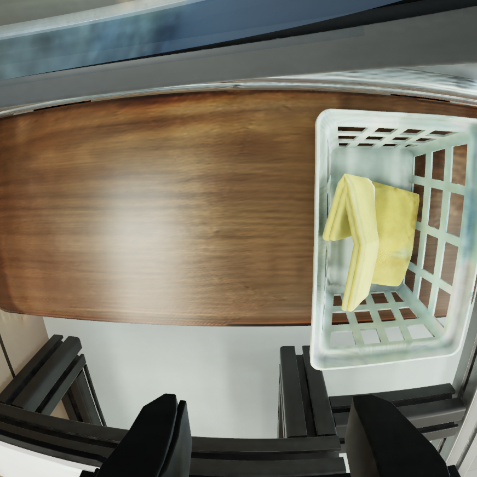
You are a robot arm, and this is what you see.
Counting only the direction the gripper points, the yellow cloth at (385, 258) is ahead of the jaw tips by 13 centimetres.
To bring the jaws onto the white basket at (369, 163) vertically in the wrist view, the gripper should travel 7 centimetres up.
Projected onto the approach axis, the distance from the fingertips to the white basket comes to 15 centimetres.
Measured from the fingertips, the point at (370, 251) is 11 centimetres away.
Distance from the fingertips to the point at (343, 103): 19 centimetres.
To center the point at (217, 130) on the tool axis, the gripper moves 3 centimetres left and 9 centimetres up.
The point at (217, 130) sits 18 centimetres from the gripper's fingertips.
